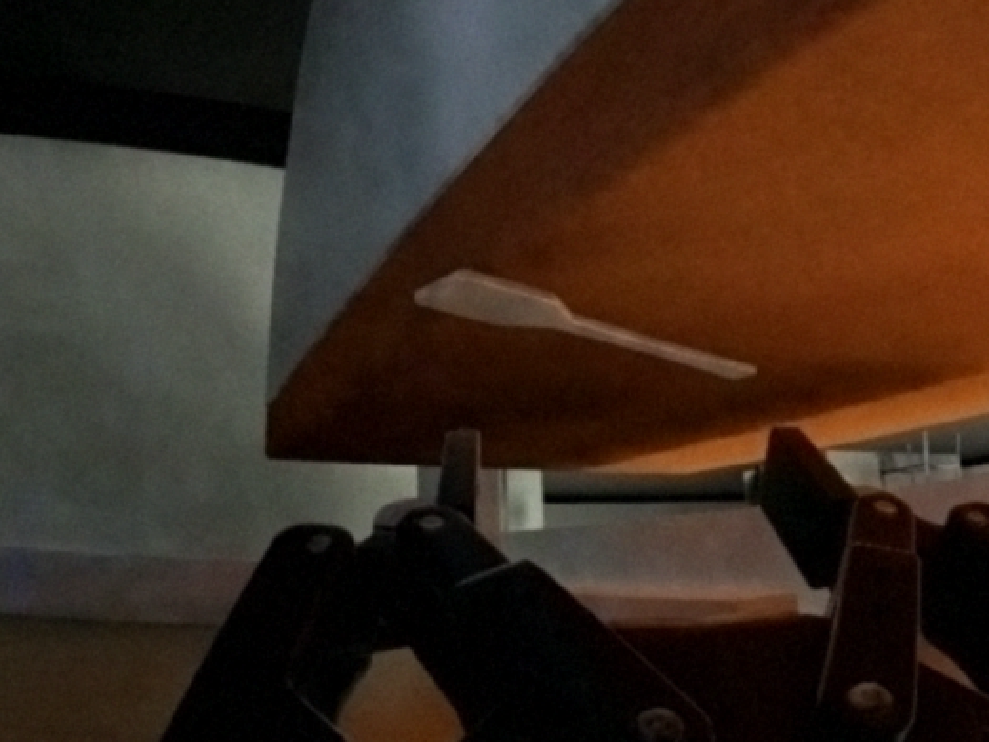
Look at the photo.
Q1. The beige utensil right of the gripper?
[A] Yes
[B] No
A1. [B]

Q2. Looking at the fingertips, which is closer: point 326,386 or point 408,369?
[A] point 408,369
[B] point 326,386
A2. [A]

Q3. gripper pushed 0.9 cm where it points... still short of the beige utensil?
[A] Yes
[B] No
A3. [A]

Q4. From what the wrist cam shows, up or down to be dead-on the beige utensil?
[A] up
[B] down
A4. [A]

